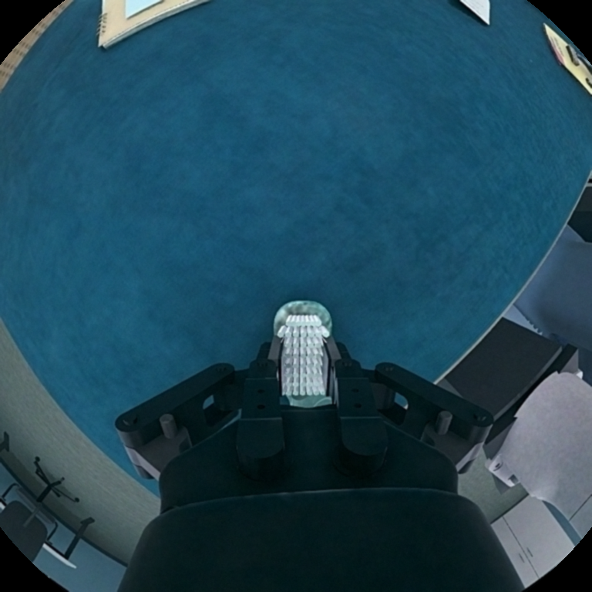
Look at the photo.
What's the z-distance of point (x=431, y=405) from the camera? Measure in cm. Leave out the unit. 8.0
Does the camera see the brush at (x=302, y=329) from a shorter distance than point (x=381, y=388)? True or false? false
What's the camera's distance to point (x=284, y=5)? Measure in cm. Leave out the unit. 12.1
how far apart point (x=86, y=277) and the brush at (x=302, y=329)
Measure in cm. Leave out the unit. 19.2
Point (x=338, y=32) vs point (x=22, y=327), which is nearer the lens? point (x=338, y=32)
